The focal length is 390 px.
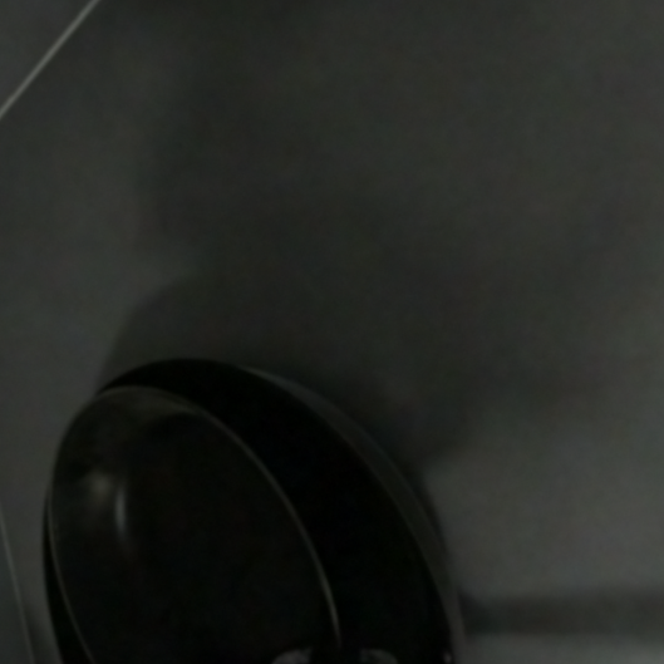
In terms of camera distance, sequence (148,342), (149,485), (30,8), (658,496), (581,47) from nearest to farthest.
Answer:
(658,496), (581,47), (149,485), (148,342), (30,8)

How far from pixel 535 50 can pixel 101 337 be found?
29.7 centimetres

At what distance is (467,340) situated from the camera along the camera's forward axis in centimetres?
16.3

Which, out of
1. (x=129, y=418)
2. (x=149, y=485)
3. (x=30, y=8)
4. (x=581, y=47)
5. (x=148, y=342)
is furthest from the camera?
(x=30, y=8)

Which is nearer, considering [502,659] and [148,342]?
[502,659]

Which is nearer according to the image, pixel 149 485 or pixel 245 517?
pixel 245 517

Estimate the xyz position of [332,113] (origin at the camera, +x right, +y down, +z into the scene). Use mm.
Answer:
(2, -101, 206)

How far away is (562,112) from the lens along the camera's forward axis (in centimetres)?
15.3

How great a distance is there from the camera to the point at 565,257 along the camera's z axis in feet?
0.483

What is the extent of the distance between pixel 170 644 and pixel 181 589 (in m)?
0.036

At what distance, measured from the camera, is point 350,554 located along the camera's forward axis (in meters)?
0.177

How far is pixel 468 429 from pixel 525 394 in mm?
28

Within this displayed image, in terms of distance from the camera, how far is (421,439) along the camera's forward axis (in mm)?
169

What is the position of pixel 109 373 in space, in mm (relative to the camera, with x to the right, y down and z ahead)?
(-155, 34, 287)

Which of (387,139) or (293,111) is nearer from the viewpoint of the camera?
(387,139)

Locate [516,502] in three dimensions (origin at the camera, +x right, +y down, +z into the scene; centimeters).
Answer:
(7.8, 7.3, 14.6)

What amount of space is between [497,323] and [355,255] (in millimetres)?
75

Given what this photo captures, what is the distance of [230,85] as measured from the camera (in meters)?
0.240

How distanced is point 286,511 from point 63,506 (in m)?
0.140

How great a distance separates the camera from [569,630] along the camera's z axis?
5.16 inches

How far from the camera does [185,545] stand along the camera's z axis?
0.721ft

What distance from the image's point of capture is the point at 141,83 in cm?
27.8
